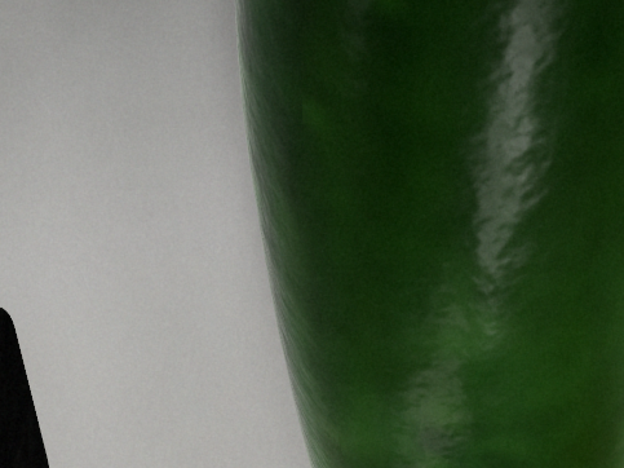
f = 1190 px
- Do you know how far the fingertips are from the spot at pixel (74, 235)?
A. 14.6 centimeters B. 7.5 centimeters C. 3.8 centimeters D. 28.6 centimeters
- B
